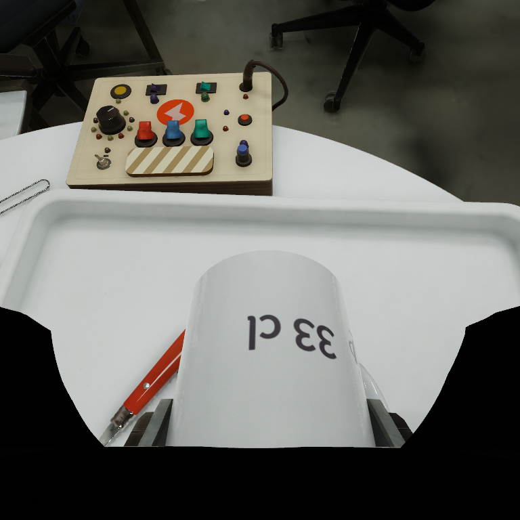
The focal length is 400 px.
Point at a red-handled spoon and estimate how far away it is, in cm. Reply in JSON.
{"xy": [130, 404], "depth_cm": 29.4}
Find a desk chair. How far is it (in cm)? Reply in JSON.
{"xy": [368, 21], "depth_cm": 145.1}
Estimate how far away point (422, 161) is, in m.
1.340
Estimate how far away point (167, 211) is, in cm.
36.8
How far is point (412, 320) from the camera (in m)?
0.325
